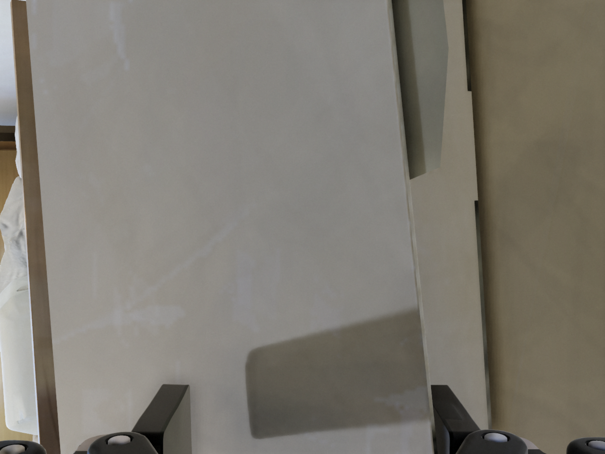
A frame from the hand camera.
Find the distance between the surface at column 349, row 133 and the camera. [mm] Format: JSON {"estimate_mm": 146}
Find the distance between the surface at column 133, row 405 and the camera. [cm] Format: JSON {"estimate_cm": 19.8}
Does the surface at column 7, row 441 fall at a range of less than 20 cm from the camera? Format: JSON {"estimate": true}
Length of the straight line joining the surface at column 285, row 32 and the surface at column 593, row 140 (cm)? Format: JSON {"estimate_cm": 17.0}
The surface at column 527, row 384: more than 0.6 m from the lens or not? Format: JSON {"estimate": false}
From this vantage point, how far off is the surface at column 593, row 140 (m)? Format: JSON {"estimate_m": 0.270}
